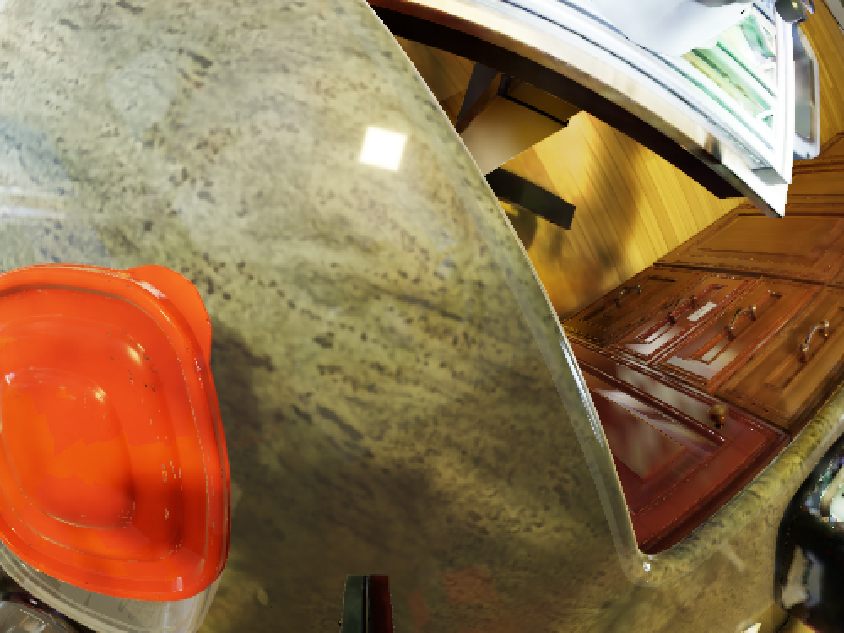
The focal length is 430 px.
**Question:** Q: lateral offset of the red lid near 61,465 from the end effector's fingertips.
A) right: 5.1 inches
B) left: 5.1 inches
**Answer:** B

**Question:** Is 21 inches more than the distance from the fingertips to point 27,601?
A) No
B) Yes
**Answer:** B

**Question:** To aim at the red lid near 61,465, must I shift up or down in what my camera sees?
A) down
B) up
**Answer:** B

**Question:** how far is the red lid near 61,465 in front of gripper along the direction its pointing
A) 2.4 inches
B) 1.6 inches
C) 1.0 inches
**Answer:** C

